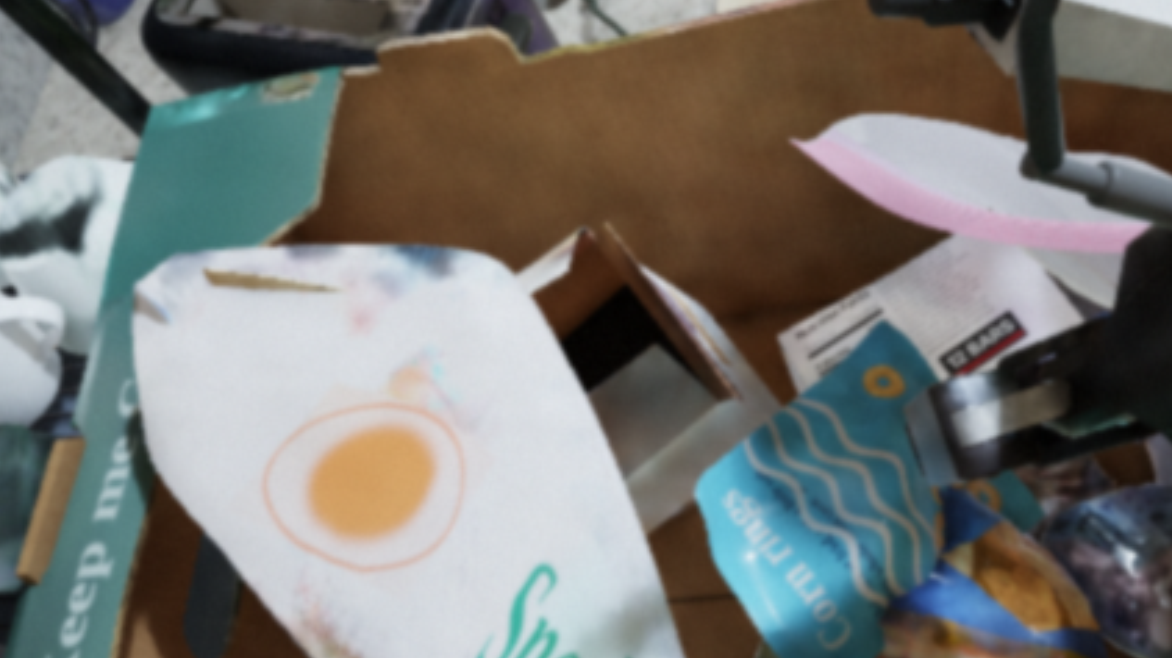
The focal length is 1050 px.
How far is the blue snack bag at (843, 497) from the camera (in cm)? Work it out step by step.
True span ~ 10.7 cm
Opposite edges: (773, 416), (919, 584)
Apparent span = sqrt((919 - 773)**2 + (584 - 416)**2) = 223 px
Distance = focal length * true span / apparent span = 1050 * 10.7 / 223 = 50.4 cm
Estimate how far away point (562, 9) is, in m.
0.87
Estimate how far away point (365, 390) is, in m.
0.36
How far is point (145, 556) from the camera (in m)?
0.46
